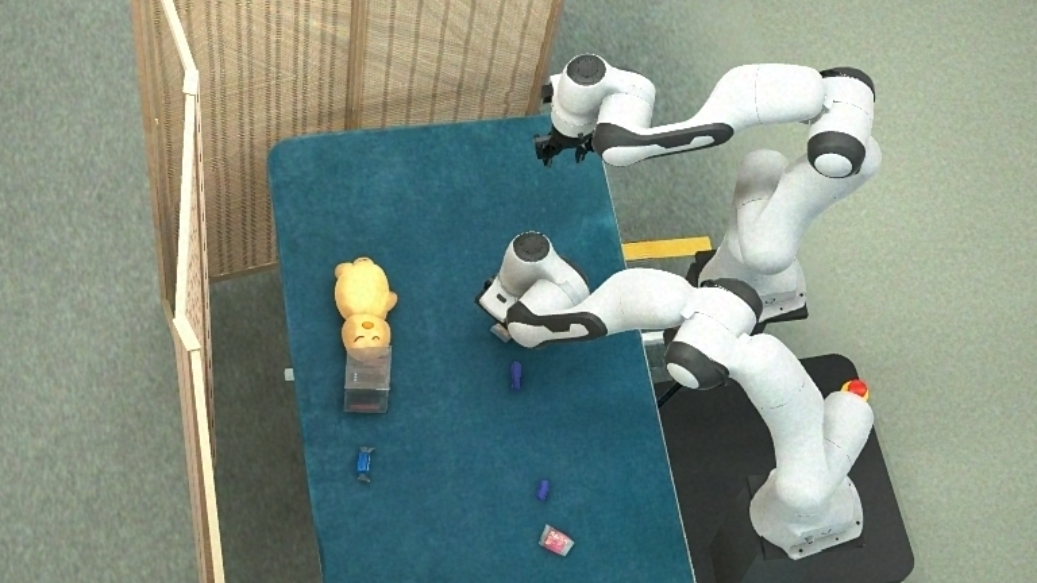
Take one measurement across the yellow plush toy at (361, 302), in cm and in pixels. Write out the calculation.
Real size ~ 12.2 cm
Endpoints: (336, 304), (396, 300)
Size in pixels = sqrt((396 - 336)**2 + (304 - 300)**2) = 60 px
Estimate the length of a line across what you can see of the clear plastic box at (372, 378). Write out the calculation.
Real size ~ 8.5 cm
Endpoints: (345, 377), (389, 379)
Size in pixels = sqrt((389 - 345)**2 + (379 - 377)**2) = 44 px
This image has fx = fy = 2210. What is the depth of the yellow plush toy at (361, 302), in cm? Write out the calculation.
Distance = focal length * real size / size in pixels = 2210 * 12.2 / 60 = 449.4 cm
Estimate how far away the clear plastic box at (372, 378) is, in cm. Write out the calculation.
Distance = focal length * real size / size in pixels = 2210 * 8.5 / 44 = 426.9 cm
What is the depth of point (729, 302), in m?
3.895
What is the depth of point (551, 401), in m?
4.402
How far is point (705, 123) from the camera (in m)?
3.939
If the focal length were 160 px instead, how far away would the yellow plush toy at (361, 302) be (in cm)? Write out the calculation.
Distance = focal length * real size / size in pixels = 160 * 12.2 / 60 = 32.5 cm
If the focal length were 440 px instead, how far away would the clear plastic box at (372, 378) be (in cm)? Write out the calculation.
Distance = focal length * real size / size in pixels = 440 * 8.5 / 44 = 85.0 cm
